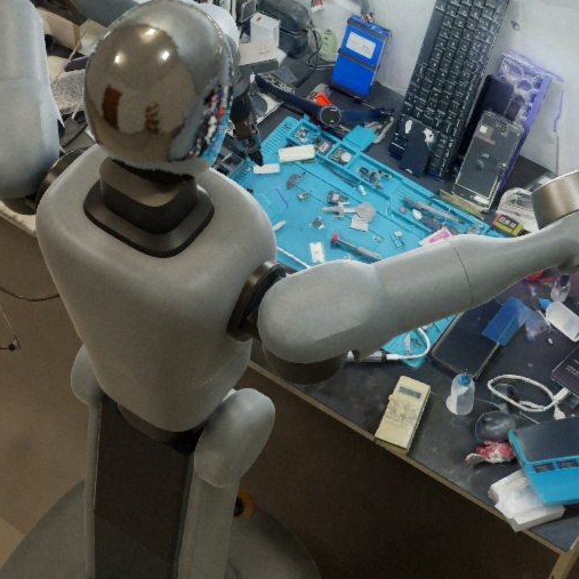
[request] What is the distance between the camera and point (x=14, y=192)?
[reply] Roughly 1.64 m.
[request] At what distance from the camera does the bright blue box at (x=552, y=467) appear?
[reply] The depth is 1.97 m.
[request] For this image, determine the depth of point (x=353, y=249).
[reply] It's roughly 2.21 m from the lens.
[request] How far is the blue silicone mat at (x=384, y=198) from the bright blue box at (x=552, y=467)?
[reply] Straight line: 0.56 m.
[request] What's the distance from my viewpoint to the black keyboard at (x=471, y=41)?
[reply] Approximately 2.16 m.
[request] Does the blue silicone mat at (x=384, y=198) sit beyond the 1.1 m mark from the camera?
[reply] yes
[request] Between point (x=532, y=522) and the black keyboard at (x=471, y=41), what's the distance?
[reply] Roughly 0.76 m.
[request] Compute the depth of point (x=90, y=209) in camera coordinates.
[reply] Depth: 1.53 m.
